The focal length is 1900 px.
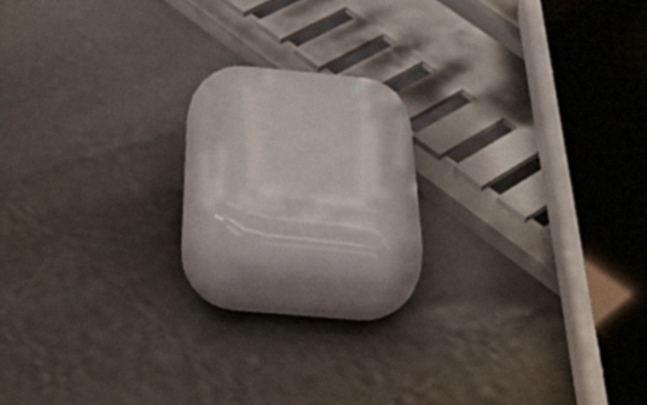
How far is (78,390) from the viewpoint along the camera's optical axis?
317mm

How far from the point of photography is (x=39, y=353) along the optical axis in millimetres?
322

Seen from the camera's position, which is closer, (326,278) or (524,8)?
(326,278)

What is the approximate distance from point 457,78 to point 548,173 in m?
0.039

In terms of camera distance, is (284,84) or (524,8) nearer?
(284,84)

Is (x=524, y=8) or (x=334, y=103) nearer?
(x=334, y=103)

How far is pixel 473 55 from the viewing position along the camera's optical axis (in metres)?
0.392

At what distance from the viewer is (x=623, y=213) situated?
34.5 cm

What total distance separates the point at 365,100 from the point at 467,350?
0.164ft

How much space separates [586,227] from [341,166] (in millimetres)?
46

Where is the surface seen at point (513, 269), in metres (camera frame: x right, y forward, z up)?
(0.036, 0.354, -0.012)

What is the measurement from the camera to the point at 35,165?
14.07 inches

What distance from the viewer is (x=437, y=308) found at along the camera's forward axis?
0.344 m

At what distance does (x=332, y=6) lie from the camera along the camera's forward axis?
398mm

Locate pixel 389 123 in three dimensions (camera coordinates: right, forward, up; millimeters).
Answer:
(12, 347, 14)

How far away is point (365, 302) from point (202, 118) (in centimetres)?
4.7

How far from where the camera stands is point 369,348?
33.4cm
